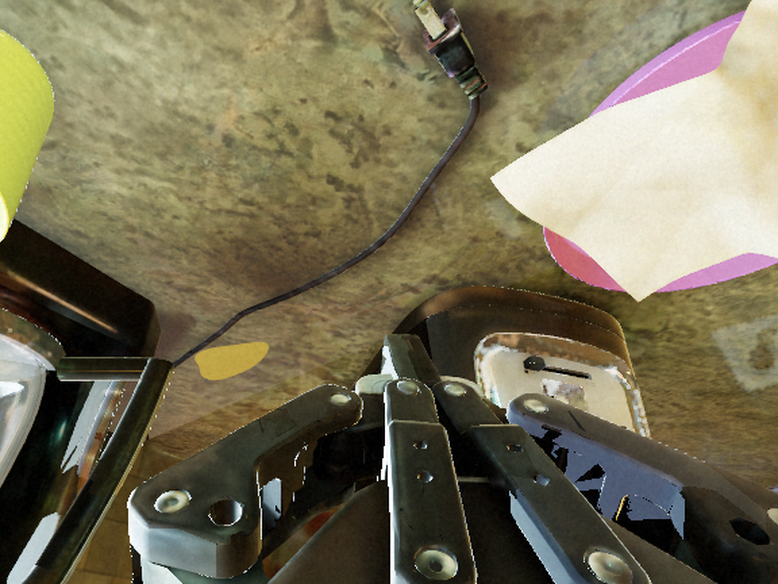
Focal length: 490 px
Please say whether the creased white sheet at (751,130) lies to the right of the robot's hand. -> yes
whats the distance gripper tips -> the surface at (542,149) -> approximately 13.8 cm
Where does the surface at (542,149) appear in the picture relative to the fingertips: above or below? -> above
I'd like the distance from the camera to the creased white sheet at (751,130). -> approximately 21.7 cm
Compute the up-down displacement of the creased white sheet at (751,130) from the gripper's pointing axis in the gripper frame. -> up: 7.7 cm
